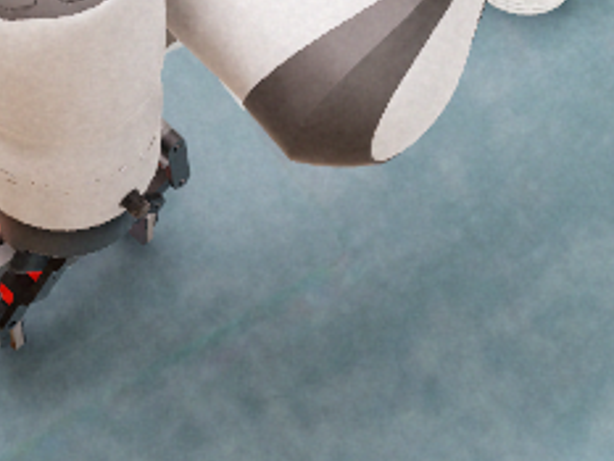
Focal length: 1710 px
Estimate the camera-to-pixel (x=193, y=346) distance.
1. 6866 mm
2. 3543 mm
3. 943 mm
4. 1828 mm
3
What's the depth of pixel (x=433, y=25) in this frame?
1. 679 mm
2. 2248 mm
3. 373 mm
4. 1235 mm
1
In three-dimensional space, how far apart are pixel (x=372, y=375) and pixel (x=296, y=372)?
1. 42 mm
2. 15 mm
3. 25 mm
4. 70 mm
1
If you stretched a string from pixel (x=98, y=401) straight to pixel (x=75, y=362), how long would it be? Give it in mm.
26 mm.
